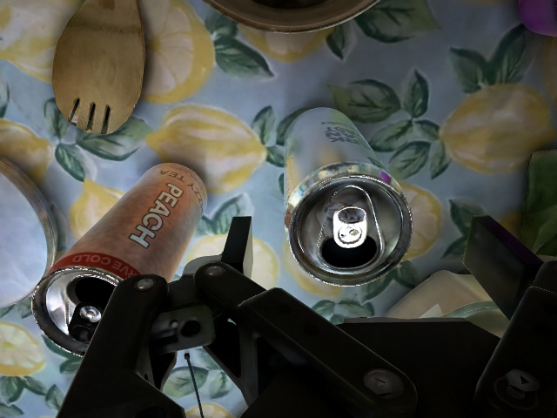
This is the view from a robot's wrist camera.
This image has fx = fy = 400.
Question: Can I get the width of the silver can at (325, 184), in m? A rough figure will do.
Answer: ~0.05 metres

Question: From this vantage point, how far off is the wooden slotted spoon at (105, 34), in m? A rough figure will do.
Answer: ~0.28 metres

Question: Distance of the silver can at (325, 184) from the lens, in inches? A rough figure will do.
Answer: ~7 inches

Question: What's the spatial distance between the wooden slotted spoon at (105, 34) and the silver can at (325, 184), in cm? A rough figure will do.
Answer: ~21 centimetres

